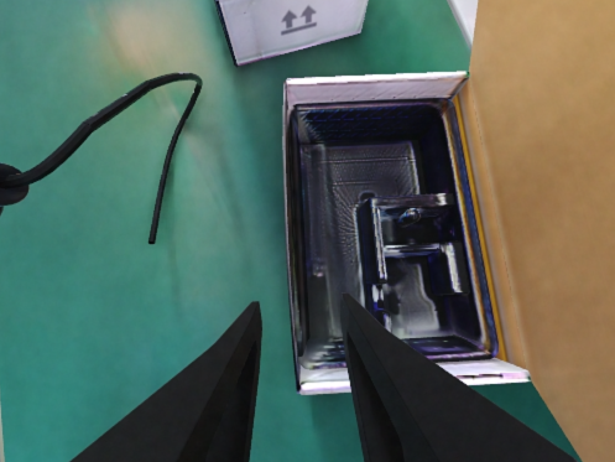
[INFO] greater camera distance (the black cord at <14, 182>, the surface at <288, 378>): the surface at <288, 378>
[INFO] the surface at <418, 321> or the surface at <599, 112> farther away: the surface at <418, 321>
[INFO] the surface at <225, 283> distance from lens: 19.8 cm
[INFO] Euclidean the black cord at <14, 182>–the surface at <288, 378>: 17.4 cm
[INFO] the surface at <348, 349> or the surface at <265, 22> farther away: the surface at <265, 22>
[INFO] Euclidean the surface at <265, 22>–the surface at <287, 380>: 25.8 cm
[INFO] the surface at <287, 380> camera depth: 18.7 cm
[INFO] measured distance the surface at <348, 349> to the surface at <225, 283>: 12.4 cm
